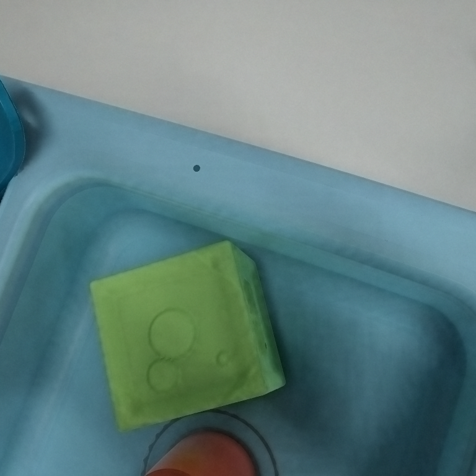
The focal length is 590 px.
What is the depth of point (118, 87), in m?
0.329
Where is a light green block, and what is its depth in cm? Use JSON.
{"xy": [180, 323], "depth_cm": 20.5}
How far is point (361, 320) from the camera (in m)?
0.243
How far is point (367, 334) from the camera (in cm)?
24.2
